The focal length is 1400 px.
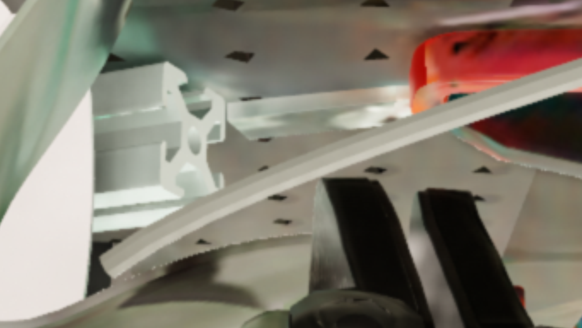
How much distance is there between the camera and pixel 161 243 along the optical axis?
0.780 ft

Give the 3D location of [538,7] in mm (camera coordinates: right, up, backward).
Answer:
(42, 26, -241)

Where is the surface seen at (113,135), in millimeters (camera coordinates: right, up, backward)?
(-35, 6, -274)

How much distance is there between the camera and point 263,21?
248 mm

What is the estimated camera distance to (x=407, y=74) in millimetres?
273

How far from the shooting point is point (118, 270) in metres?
0.24

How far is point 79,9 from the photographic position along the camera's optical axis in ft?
0.72

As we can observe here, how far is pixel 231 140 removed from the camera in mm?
316

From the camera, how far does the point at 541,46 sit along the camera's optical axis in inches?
9.74

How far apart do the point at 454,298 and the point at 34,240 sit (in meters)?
0.13

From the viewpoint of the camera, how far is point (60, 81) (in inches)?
8.78

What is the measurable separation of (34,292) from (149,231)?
0.094 ft

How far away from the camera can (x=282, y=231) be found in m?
0.40

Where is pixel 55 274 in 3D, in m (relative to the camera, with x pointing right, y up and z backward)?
(-0.043, -0.020, -0.251)
